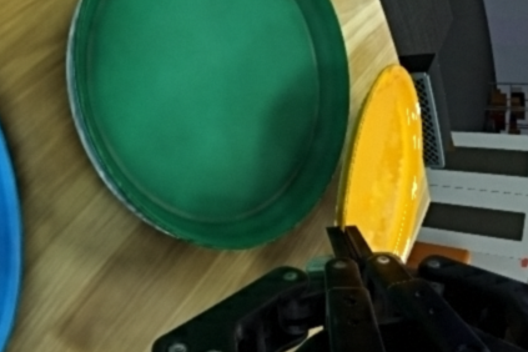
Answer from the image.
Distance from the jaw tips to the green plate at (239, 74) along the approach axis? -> 4.0 cm.
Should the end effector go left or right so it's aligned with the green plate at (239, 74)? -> Left.
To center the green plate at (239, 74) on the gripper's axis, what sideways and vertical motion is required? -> 5.2 cm left, then 8.3 cm up.
